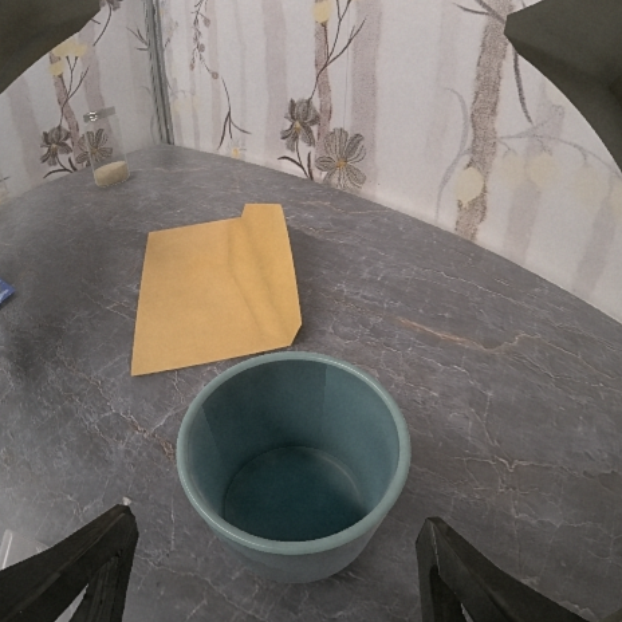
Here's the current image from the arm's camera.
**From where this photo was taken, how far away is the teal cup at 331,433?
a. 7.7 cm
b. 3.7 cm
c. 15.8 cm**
c. 15.8 cm

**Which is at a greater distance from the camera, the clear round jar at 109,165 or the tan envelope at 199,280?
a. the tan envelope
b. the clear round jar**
b. the clear round jar

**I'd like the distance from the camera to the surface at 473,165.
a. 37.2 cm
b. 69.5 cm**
a. 37.2 cm

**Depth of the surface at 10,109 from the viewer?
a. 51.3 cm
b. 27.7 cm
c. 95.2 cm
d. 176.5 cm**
a. 51.3 cm

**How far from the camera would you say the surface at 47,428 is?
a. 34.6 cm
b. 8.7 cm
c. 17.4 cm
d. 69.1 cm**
c. 17.4 cm

